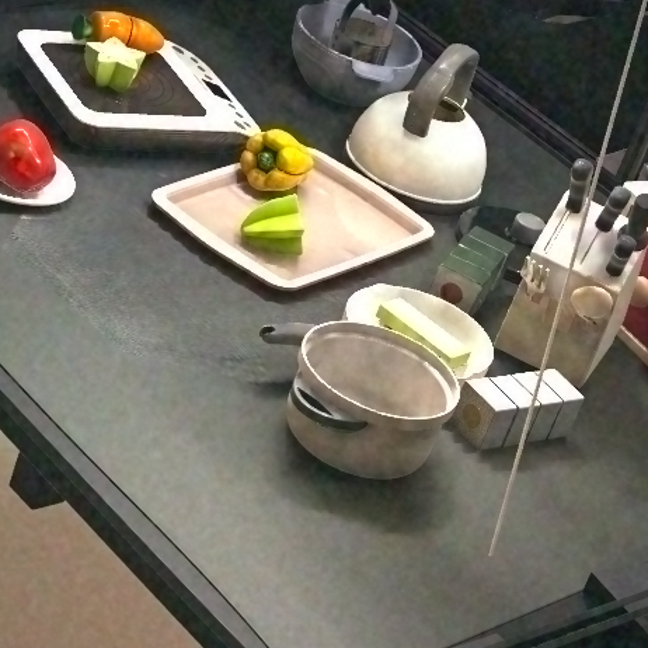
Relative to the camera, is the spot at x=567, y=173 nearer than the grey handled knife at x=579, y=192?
No
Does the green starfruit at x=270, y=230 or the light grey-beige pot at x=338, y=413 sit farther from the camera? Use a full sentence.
From the camera's viewpoint, the farther of the green starfruit at x=270, y=230 and the light grey-beige pot at x=338, y=413 is the green starfruit.
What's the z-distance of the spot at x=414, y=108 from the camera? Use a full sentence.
In this image, the depth of the spot at x=414, y=108 is roughly 196 cm.
